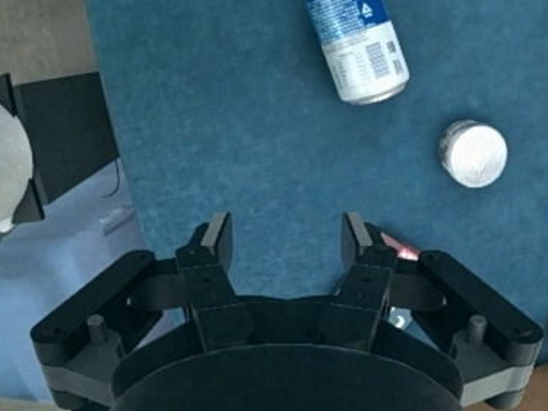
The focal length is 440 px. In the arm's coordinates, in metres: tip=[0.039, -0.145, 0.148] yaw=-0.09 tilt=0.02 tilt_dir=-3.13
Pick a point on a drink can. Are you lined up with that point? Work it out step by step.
Drink can: pixel (347, 40)
Where the gripper would land: (292, 133)
Gap right in the image: about 0.044 m
Gap up in the image: about 0.088 m
Image right, in the arm's axes = (cos(yaw), sin(yaw)) = (cos(-0.09), sin(-0.09)) = (0.996, -0.090)
Image up, in the arm's axes = (-sin(yaw), cos(yaw)) = (0.090, 0.996)
Move = gap right * image right + gap up * image up = 0.044 * (0.996, -0.090) + 0.088 * (0.090, 0.996) = (0.052, 0.084) m
Goal = tip + move = (0.039, -0.145) + (0.052, 0.084) = (0.091, -0.061) m
Length of the move = sqrt(0.052^2 + 0.084^2) = 0.099 m
Lined up (within 0.02 m)? 0.099 >= 0.02, so no
